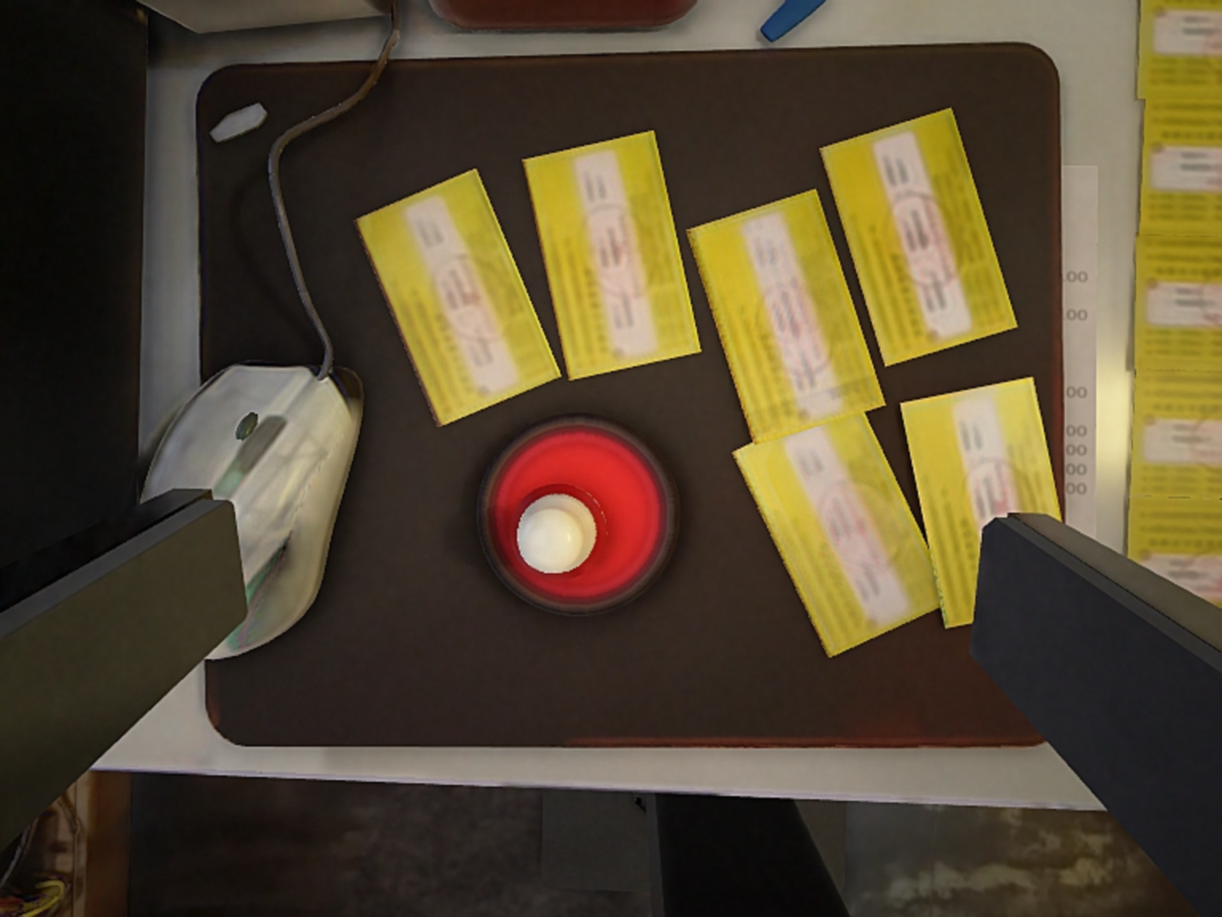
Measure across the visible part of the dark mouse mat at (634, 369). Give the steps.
Actual span ≈ 28.0 cm
Opposite edges: (634, 52), (634, 747)
Span in pixels = 747 - 52 = 695 px
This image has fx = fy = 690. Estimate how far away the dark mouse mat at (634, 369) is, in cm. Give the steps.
Distance = focal length · actual span / span in pixels = 690 · 28.0 / 695 = 27.8 cm
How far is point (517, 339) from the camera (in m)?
0.280
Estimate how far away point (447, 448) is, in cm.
28.2
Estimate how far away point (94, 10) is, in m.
0.250
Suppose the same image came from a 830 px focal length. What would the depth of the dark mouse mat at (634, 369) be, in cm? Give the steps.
Distance = focal length · actual span / span in pixels = 830 · 28.0 / 695 = 33.4 cm
